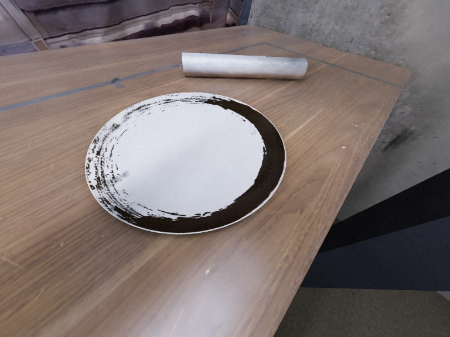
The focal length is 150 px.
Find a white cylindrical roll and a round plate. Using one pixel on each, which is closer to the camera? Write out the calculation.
White cylindrical roll: pixel (261, 68), depth ≈ 36.6 cm
Round plate: pixel (166, 172), depth ≈ 19.3 cm
Compare the depths: 19.3 < 36.6
Closer: round plate
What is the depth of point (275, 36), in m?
0.693
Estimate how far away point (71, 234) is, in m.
0.145
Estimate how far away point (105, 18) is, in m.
0.443
